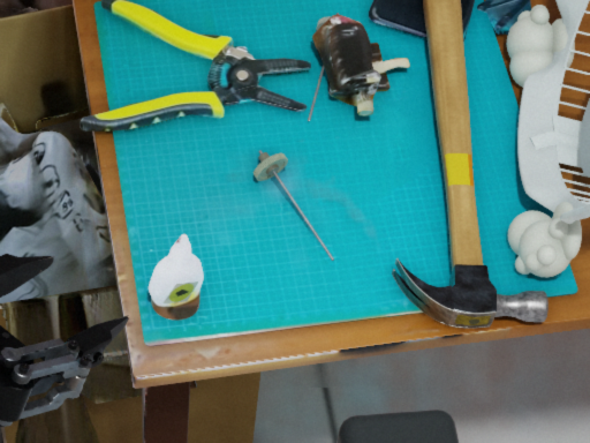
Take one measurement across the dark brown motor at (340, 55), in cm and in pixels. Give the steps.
True size ≈ 6.9 cm
Endpoints: (313, 34), (386, 91)
Size in the image = √((386 - 313)² + (91 - 34)²) = 93 px
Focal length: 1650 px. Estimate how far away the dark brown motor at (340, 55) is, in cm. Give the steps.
Depth = focal length · true size / size in the image = 1650 · 6.9 / 93 = 122.4 cm
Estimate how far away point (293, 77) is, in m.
1.237
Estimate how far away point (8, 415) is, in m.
0.874
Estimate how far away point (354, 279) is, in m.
1.141
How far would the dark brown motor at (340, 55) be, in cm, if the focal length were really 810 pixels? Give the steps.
Depth = focal length · true size / size in the image = 810 · 6.9 / 93 = 60.1 cm
